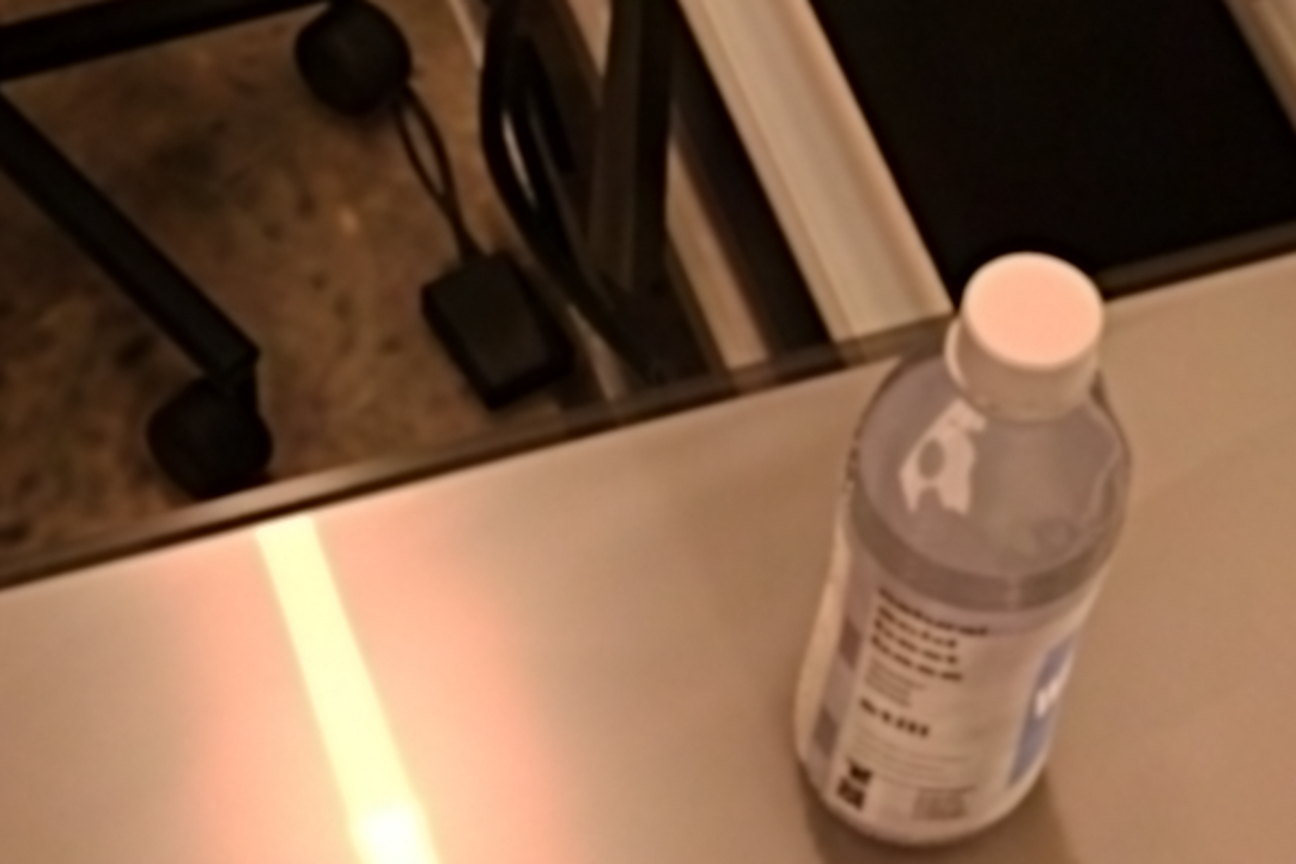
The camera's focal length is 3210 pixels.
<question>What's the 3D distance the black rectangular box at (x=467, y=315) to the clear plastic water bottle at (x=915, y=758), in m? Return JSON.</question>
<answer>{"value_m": 1.13}</answer>
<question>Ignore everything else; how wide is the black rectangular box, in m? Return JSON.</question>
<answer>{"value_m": 0.06}</answer>
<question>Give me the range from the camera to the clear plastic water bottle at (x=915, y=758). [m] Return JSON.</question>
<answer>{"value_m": 0.80}</answer>
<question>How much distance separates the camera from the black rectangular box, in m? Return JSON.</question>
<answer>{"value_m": 1.88}</answer>
